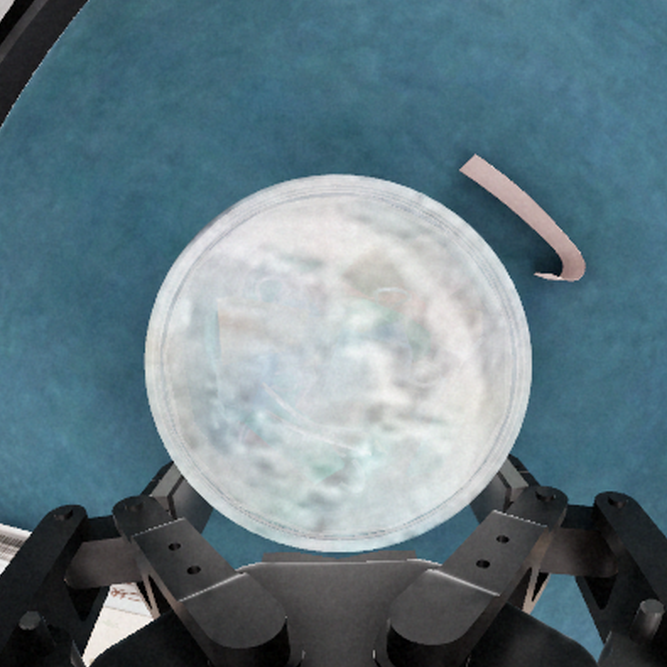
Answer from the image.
How far is the pink strip at (x=573, y=255) from me, looking through this camera?

6.2 in

Checking: how far is point (x=195, y=600) from my camera right now?

2.2 in

Between point (x=573, y=514) and point (x=623, y=569), which is further from where the shot was taken?

point (x=573, y=514)

Depth estimate for point (x=292, y=559), please.

3.2 in

